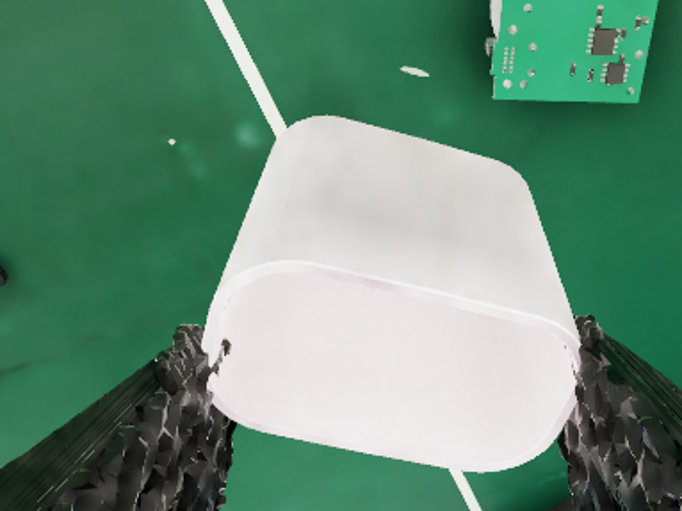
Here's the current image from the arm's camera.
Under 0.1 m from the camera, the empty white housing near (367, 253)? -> yes
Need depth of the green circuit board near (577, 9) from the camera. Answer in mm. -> approx. 146 mm
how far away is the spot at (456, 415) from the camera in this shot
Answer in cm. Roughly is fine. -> approx. 10 cm
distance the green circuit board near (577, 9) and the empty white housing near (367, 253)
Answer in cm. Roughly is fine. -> approx. 10 cm
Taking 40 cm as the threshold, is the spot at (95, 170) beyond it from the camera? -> no
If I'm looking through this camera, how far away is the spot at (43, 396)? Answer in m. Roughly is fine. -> approx. 0.26 m
